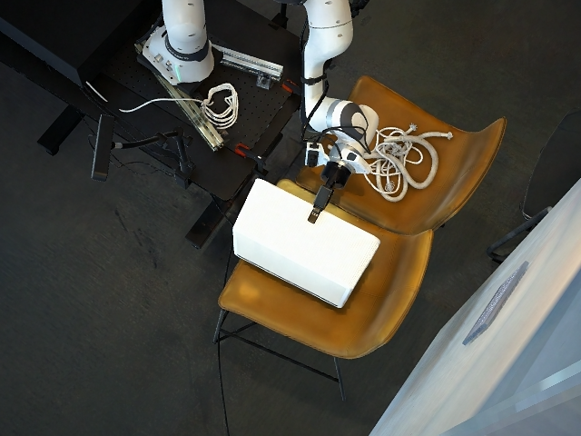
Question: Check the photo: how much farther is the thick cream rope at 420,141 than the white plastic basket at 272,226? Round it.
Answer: 0.4 m

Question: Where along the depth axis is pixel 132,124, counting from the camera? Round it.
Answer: 2.5 m

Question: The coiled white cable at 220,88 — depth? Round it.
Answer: 2.6 m

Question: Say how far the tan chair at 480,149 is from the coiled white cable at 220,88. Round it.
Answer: 0.8 m

